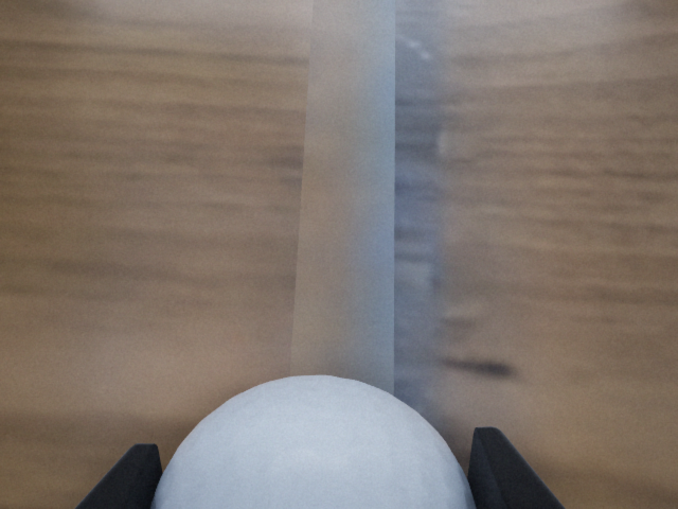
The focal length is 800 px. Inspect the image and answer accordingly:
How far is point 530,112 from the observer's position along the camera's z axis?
0.163 metres

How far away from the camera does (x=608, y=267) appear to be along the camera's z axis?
0.148 m

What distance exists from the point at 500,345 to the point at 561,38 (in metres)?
0.071

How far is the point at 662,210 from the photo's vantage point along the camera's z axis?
0.504ft

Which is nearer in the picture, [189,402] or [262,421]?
[262,421]

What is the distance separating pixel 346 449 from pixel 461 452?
5.0 centimetres

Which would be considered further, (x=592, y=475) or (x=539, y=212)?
(x=539, y=212)

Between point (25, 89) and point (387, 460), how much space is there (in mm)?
118

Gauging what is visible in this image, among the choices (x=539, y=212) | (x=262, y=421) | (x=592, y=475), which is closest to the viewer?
(x=262, y=421)

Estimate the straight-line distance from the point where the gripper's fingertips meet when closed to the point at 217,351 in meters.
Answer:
0.039

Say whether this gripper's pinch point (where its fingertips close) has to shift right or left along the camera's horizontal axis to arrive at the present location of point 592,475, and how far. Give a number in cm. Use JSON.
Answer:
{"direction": "right", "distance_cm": 4.5}

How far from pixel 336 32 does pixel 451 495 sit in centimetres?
11.0

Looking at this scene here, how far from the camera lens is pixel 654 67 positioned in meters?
0.168

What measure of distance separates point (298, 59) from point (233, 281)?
0.170ft

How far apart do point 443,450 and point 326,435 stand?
0.017 metres

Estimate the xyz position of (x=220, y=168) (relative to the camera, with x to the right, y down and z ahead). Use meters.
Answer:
(-0.023, -0.017, 0.158)

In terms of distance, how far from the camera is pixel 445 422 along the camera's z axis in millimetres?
136

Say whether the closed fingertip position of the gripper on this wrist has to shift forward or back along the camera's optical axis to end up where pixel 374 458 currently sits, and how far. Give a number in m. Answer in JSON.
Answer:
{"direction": "back", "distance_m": 0.019}

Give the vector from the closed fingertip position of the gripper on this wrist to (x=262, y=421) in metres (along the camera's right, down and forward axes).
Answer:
(-0.006, -0.009, -0.016)

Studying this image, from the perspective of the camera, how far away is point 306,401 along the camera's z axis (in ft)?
0.313

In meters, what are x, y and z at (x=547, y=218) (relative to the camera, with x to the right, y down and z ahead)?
(0.040, -0.007, 0.153)

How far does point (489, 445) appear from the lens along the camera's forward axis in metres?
0.097

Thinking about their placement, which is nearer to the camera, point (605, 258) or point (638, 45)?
point (605, 258)

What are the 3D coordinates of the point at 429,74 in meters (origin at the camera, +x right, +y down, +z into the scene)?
(0.019, -0.037, 0.167)

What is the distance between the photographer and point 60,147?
0.160 metres

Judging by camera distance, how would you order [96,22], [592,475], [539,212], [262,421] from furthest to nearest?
[96,22], [539,212], [592,475], [262,421]

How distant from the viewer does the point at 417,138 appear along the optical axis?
16.1cm
